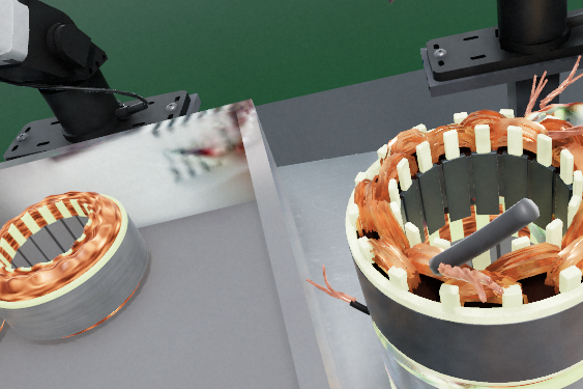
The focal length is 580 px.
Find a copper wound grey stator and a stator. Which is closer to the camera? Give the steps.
Copper wound grey stator: pixel (484, 329), depth: about 19.6 cm
Stator: pixel (28, 280), depth: about 38.9 cm
Depths: 19.6 < 38.9
Closer: copper wound grey stator
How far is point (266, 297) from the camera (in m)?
0.41
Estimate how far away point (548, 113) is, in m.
0.41
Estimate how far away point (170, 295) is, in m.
0.43
